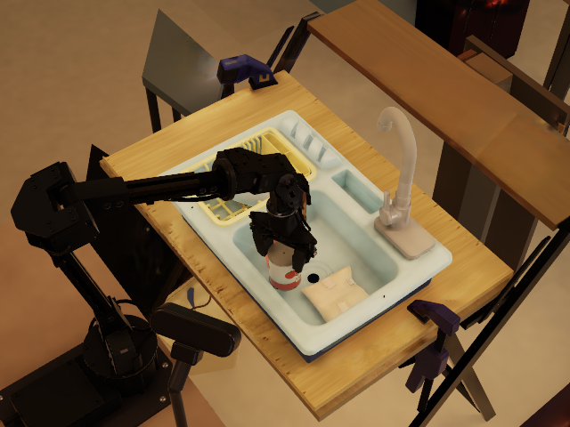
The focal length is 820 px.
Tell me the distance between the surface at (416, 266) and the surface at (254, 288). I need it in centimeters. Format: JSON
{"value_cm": 22.9}
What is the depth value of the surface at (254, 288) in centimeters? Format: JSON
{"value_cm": 112.2}
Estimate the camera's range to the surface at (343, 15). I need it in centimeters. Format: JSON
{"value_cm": 153.2}
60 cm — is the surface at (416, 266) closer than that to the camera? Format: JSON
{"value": false}
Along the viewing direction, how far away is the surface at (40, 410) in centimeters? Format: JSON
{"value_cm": 107.3}
